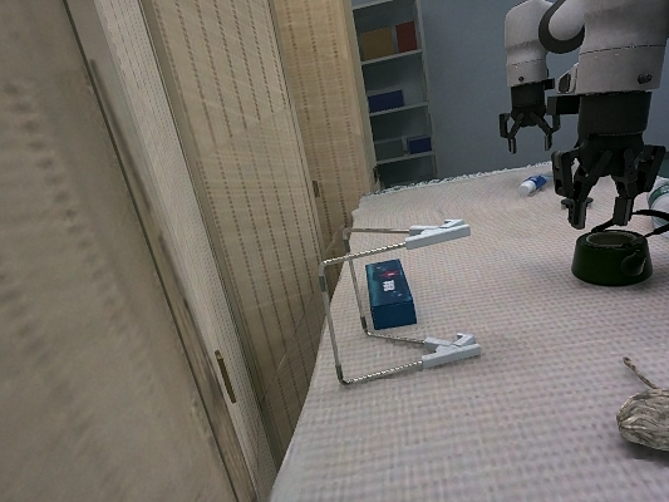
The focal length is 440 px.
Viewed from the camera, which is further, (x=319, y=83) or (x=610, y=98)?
(x=319, y=83)

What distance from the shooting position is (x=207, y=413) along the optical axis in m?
0.381

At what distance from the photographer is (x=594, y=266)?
0.592 metres

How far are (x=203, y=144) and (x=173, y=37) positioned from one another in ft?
0.595

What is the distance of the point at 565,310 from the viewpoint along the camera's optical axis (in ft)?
1.837

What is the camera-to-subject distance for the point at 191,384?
0.369 metres

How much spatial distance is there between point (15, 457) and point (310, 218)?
943 millimetres

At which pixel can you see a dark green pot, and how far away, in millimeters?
(625, 252), 570 millimeters

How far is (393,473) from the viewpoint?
14.66 inches

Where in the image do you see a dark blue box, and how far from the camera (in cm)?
(401, 313), 59.7 cm

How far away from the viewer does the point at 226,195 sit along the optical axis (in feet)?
2.792

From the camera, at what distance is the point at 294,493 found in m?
0.373

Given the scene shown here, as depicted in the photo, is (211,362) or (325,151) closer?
(211,362)

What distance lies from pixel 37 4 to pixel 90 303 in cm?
19.3

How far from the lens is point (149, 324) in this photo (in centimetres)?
33.7

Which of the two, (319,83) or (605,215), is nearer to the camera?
(605,215)

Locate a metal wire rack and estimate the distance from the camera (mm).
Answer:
[429, 234], 453 mm

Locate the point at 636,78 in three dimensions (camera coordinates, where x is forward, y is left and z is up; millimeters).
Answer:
(496, -342, 195)

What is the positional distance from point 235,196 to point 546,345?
616mm

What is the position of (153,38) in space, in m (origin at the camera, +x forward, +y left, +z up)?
(0.703, 0.288, 0.339)
